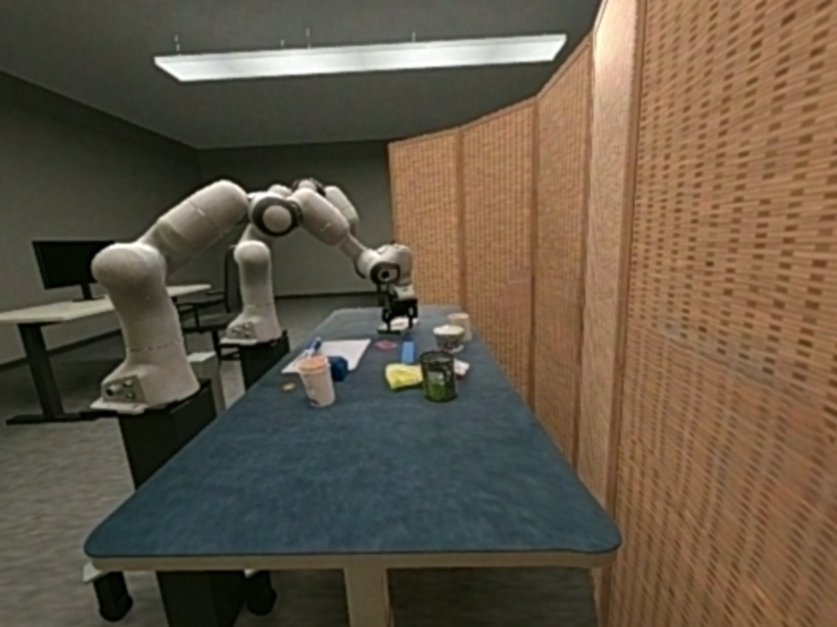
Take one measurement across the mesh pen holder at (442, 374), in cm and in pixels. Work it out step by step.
Physical size ≈ 13.0 cm
Edges: (436, 349), (438, 402)
Size in the image = √((438 - 436)² + (402 - 349)²) = 53 px
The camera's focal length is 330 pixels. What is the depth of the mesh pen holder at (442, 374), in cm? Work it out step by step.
Depth = focal length · physical size / size in the image = 330 · 13.0 / 53 = 80.9 cm
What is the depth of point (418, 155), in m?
2.06
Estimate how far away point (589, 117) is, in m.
1.08
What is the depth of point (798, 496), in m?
0.36
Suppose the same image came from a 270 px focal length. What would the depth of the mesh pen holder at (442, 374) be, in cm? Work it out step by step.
Depth = focal length · physical size / size in the image = 270 · 13.0 / 53 = 66.2 cm
